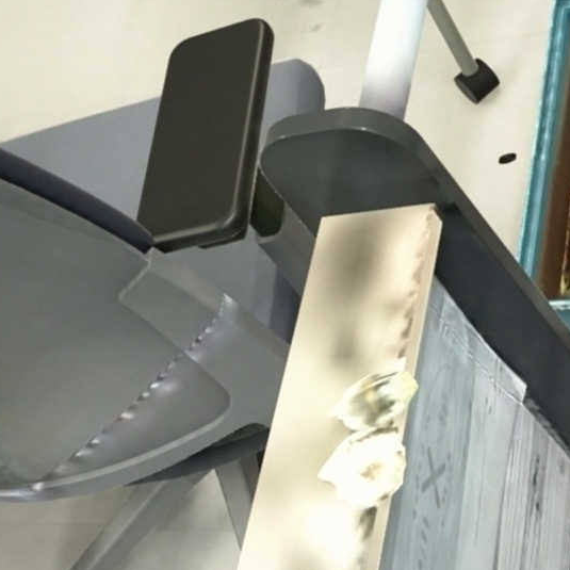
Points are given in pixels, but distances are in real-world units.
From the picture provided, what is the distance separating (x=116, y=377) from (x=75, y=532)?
77.8 cm

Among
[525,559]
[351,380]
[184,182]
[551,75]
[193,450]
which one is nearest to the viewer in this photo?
[351,380]

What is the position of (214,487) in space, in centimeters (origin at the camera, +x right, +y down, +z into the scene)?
(-9.5, 27.2, 186.0)

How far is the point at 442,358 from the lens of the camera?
551mm

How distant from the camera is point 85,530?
1930 millimetres

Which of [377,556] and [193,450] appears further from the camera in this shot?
[193,450]

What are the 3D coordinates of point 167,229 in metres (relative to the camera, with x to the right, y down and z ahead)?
(-0.096, -0.045, 1.129)

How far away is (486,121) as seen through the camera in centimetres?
198.6

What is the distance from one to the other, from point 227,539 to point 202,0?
42.85 inches

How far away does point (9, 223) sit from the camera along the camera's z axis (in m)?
0.993

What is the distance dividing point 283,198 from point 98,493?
149.1cm

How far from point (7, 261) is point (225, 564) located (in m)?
0.849

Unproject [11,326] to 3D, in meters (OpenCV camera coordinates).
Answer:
(-0.220, 0.033, 1.115)

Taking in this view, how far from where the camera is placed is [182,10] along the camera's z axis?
2.500 meters

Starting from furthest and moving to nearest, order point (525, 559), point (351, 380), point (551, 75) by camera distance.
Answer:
point (551, 75) → point (525, 559) → point (351, 380)

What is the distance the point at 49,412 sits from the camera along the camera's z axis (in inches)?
49.16

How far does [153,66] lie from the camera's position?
2448 millimetres

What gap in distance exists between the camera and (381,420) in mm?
460

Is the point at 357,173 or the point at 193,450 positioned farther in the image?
the point at 193,450

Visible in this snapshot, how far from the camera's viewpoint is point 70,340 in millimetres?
1158

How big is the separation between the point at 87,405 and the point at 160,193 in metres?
0.217

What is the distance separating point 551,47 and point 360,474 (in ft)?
1.862

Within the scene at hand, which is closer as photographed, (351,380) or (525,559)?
(351,380)
